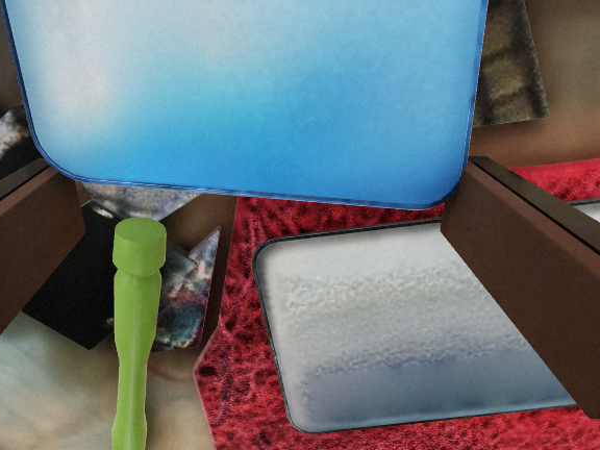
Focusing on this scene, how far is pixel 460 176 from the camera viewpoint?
80 millimetres

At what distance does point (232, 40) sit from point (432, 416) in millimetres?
135

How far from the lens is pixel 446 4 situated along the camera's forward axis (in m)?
0.07

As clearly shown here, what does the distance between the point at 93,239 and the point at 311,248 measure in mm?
63

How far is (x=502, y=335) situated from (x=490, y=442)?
0.05 metres

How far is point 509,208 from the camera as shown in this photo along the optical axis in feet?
0.21

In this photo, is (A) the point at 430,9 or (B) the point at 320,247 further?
(B) the point at 320,247

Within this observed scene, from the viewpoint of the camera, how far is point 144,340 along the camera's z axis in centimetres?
12.2

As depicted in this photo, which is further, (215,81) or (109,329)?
(109,329)

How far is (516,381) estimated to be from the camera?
0.14m

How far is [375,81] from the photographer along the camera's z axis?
73mm

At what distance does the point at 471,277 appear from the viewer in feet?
0.42

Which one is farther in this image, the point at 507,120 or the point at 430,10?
the point at 507,120

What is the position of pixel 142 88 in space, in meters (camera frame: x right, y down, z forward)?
(-0.027, -0.023, 0.070)

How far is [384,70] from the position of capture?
0.237 ft

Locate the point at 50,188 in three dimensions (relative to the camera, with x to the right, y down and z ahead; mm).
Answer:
(-43, -6, 71)

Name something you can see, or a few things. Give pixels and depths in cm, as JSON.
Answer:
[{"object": "green screwdriver", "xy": [133, 350], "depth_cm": 12.2}]
